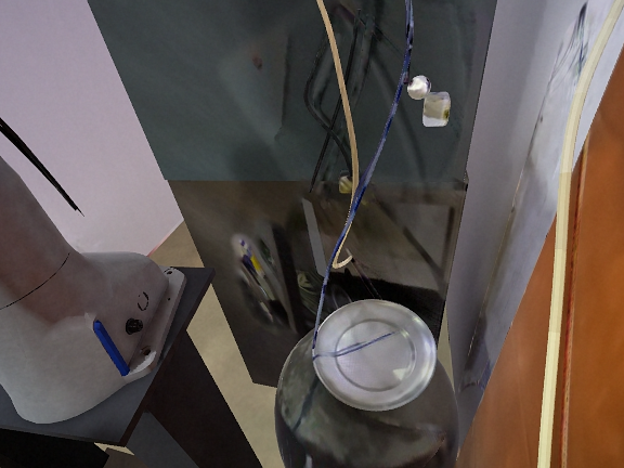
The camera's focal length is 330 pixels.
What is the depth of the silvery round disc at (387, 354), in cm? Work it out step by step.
Real span ~ 21.9 cm
Opposite edges: (312, 354), (437, 354)
Span in the image = 437 - 312 = 125 px
Depth = focal length * real span / span in the image = 330 * 21.9 / 125 = 57.8 cm
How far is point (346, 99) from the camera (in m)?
0.423
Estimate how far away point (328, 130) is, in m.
0.584
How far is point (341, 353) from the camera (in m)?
0.616
